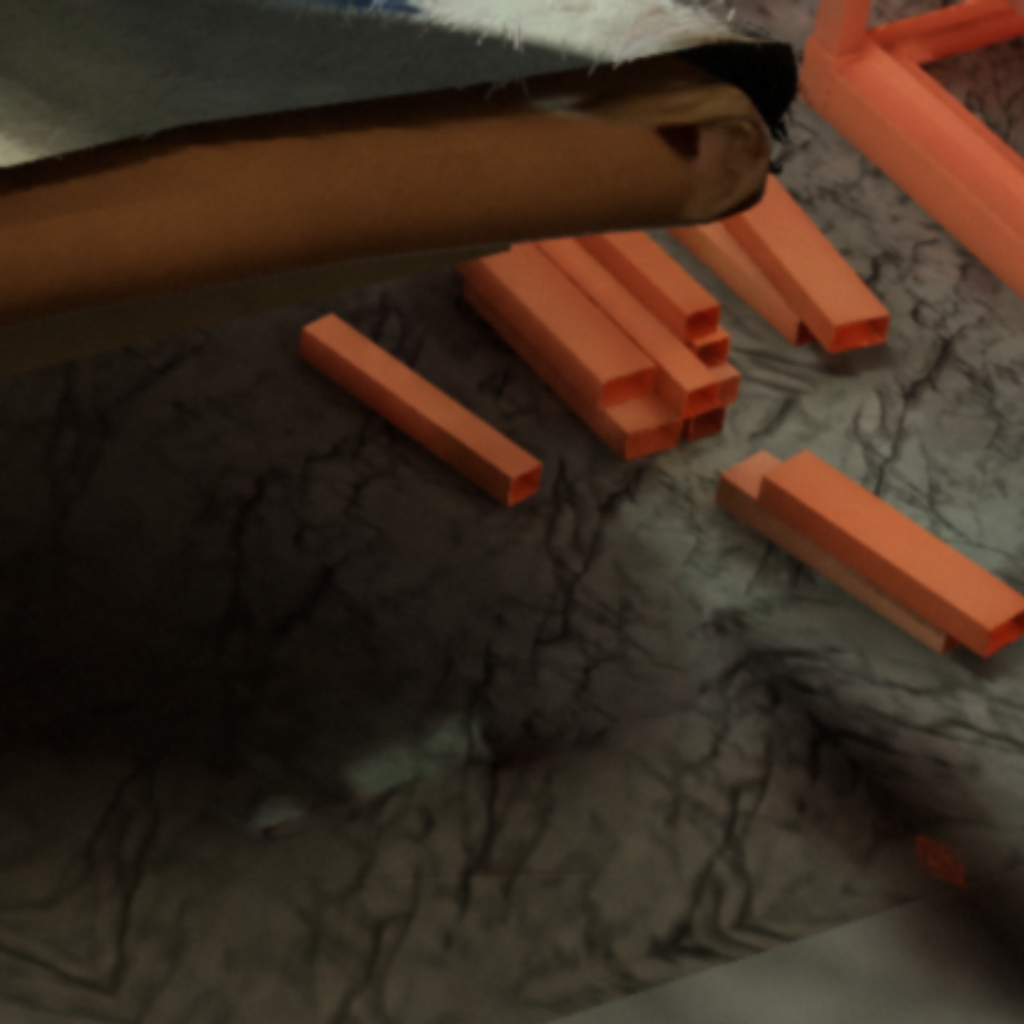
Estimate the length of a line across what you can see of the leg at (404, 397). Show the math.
True span ≈ 15.8 cm
Edges: (305, 326), (535, 492)
Span in pixels = √((535 - 305)² + (492 - 326)²) = 284 px
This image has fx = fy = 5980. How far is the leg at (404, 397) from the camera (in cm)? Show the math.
Depth = focal length · true span / span in pixels = 5980 · 15.8 / 284 = 332.7 cm
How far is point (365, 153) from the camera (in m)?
2.668
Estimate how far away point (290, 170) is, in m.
2.651
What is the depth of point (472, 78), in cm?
268.0
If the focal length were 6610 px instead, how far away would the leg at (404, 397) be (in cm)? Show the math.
Depth = focal length · true span / span in pixels = 6610 · 15.8 / 284 = 367.7 cm
